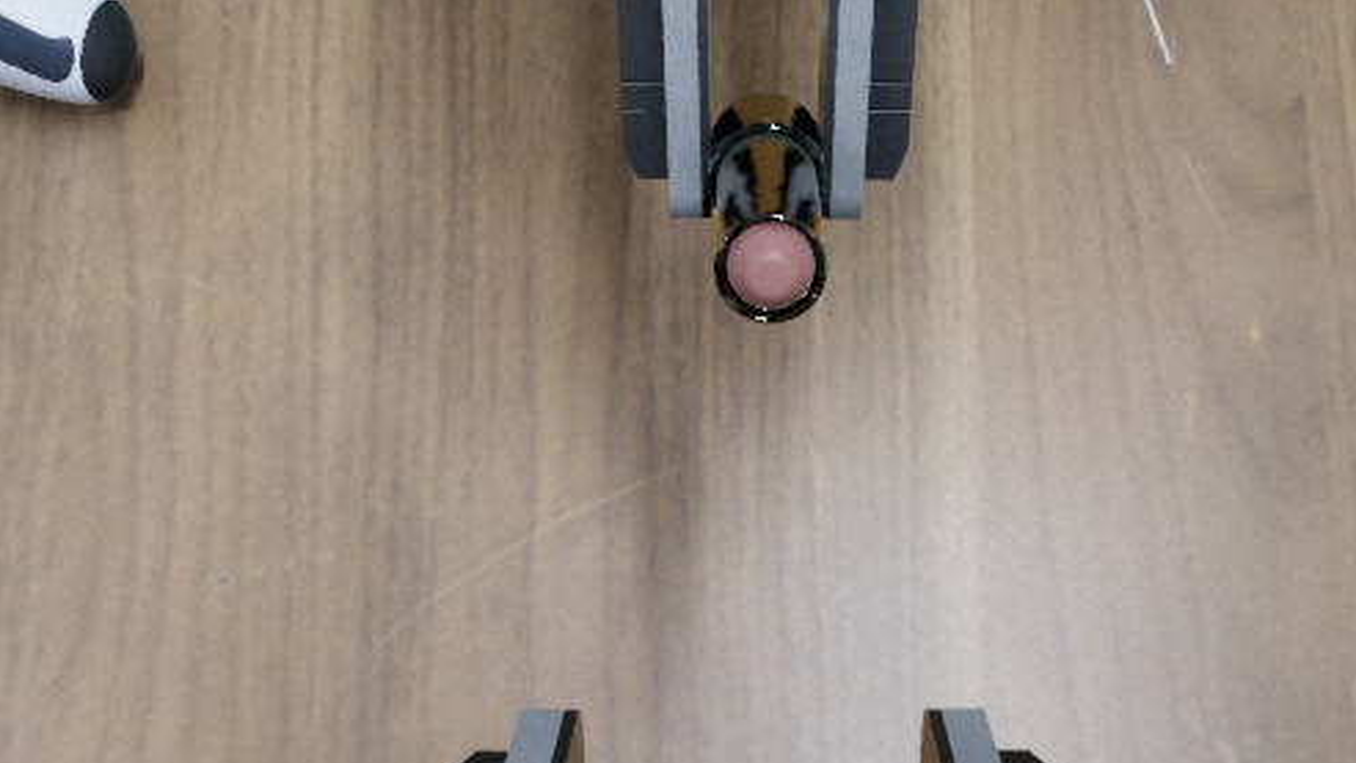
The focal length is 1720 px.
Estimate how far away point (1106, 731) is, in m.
0.36
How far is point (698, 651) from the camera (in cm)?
36.7
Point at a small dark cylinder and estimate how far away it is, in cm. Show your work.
Location: (770, 249)
Opposite edges: (713, 207), (821, 207)
Size in pixels = 821 − 713 = 108 px
Physical size ≈ 1.5 cm
Depth = focal length × physical size ÷ size in pixels = 1720 × 1.5 ÷ 108 = 23.9 cm
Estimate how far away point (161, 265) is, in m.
0.39
